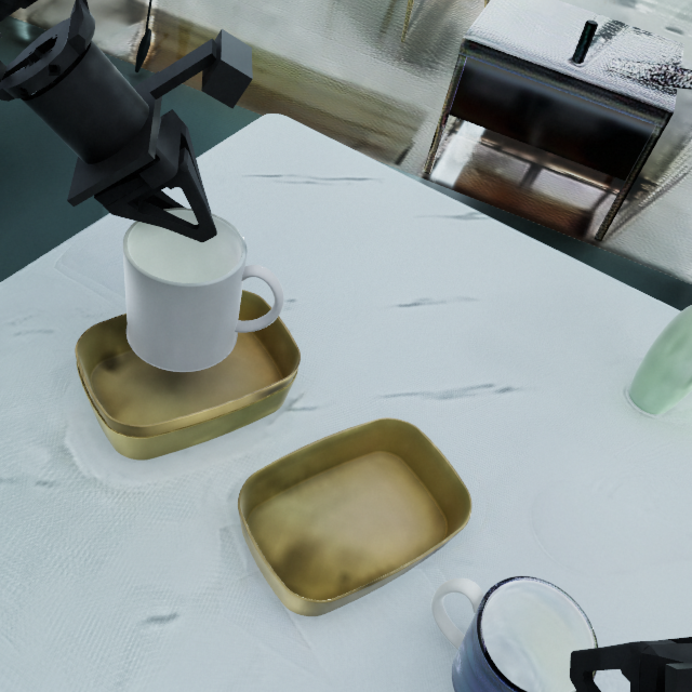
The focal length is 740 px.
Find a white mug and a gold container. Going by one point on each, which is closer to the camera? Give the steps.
White mug: at (169, 284), depth ~ 49.0 cm
Gold container: at (341, 493), depth ~ 59.8 cm
Comparison: 49.0 < 59.8
Closer: white mug
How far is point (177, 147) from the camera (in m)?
0.491
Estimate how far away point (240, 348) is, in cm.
66.4
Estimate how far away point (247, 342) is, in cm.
67.1
